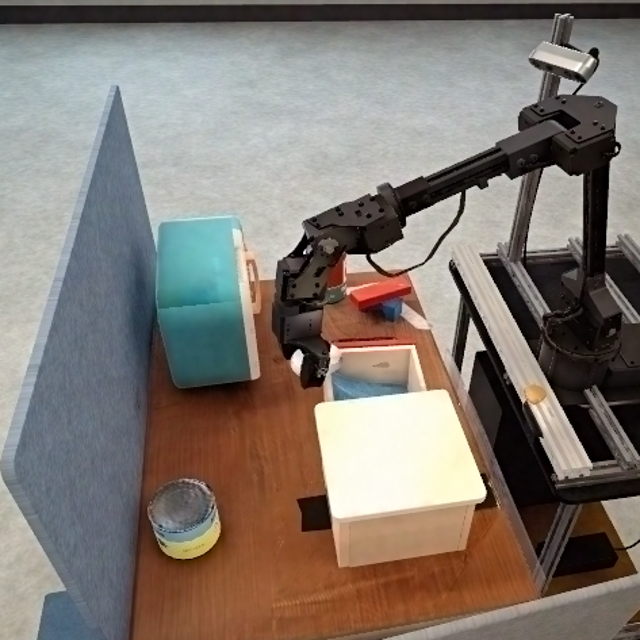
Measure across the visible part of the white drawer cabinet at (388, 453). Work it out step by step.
Real span ≈ 17.0 cm
Opposite edges: (380, 396), (405, 558)
Span in the image = √((405 − 380)² + (558 − 396)²) = 164 px
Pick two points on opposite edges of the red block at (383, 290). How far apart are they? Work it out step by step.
Real span ≈ 9.2 cm
Opposite edges: (351, 300), (409, 284)
Span in the image = √((409 − 351)² + (300 − 284)²) = 60 px
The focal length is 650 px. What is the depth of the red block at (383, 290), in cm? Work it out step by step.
Depth = focal length × real span / span in the image = 650 × 9.2 / 60 = 99.7 cm
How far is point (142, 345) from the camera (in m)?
0.833
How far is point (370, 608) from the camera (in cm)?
62.8
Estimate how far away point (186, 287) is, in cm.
74.2
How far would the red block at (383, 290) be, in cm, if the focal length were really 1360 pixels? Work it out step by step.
Depth = focal length × real span / span in the image = 1360 × 9.2 / 60 = 208.5 cm
